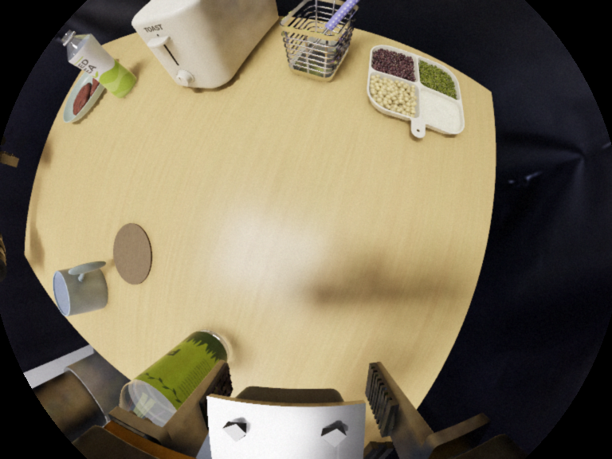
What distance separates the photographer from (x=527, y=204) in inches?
19.87

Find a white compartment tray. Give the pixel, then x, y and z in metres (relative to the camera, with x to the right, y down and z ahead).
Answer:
(398, 81), at (0.141, -0.226, 0.261)

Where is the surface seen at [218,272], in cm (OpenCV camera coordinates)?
(-11.8, 5.7, 27.5)

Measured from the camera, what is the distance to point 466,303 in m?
0.264

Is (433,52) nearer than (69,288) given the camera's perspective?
No

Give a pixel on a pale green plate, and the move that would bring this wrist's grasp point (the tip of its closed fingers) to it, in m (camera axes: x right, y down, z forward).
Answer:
[102,88], offset (-0.497, -0.433, 0.182)

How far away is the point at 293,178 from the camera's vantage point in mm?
278

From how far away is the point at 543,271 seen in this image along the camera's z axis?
1.313ft

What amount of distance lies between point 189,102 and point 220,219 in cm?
21.8

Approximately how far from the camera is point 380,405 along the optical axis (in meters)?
0.077

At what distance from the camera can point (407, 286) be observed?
26.8 cm

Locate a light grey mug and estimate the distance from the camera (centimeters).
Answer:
(84,290), 22.1 centimeters

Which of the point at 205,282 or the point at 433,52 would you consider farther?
the point at 433,52

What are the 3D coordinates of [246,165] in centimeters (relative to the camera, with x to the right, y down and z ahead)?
(-8.1, -8.7, 28.1)

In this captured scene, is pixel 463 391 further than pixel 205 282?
Yes

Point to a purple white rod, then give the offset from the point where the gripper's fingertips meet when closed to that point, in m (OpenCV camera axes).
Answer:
(347, 5), offset (0.059, -0.391, 0.077)

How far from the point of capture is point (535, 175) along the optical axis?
457 mm

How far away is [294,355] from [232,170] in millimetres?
270

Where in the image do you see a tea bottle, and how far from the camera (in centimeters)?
(123, 85), 26.9 centimeters

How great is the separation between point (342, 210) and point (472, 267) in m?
0.228

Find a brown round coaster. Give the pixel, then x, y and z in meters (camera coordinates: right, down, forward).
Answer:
(139,252), at (-0.265, 0.036, 0.276)

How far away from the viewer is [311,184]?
27.7 cm

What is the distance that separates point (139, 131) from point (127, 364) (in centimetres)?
45.1
